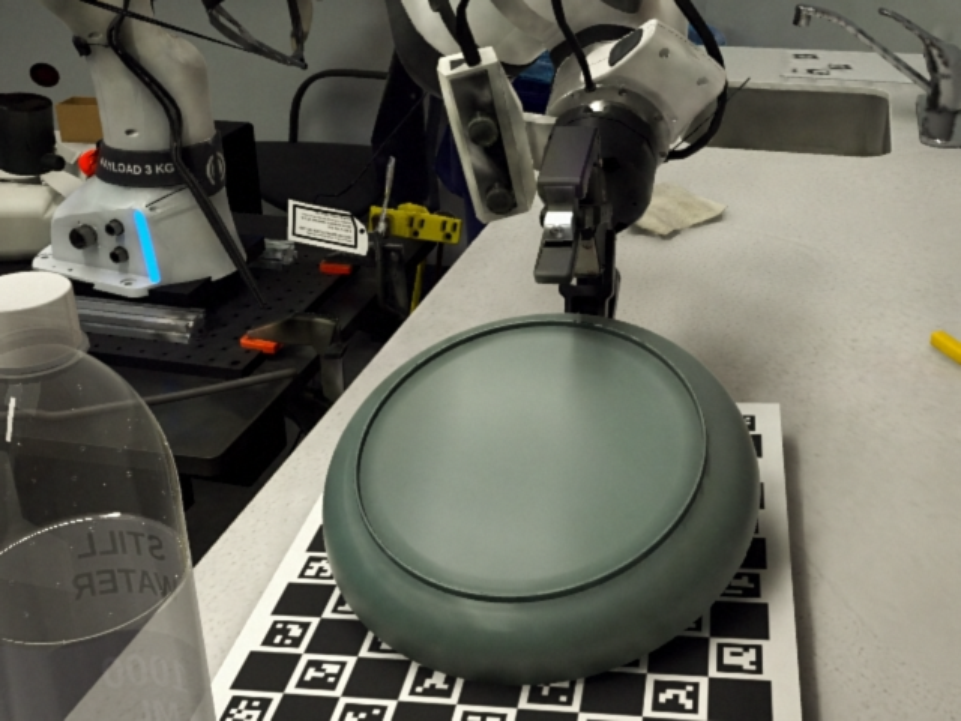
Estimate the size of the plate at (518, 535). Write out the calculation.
True size ~ 23.6 cm
Opposite edges: (326, 552), (753, 445)
Apparent size = sqrt((753 - 326)**2 + (552 - 445)**2) = 440 px
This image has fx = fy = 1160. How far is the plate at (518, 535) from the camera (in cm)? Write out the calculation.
Distance from the camera = focal length * true size / apparent size = 1160 * 23.6 / 440 = 62.2 cm
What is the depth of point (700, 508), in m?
0.589
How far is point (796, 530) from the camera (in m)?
0.722
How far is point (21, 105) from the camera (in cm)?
63.7
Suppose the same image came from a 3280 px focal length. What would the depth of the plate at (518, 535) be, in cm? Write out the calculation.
Distance from the camera = focal length * true size / apparent size = 3280 * 23.6 / 440 = 175.9 cm
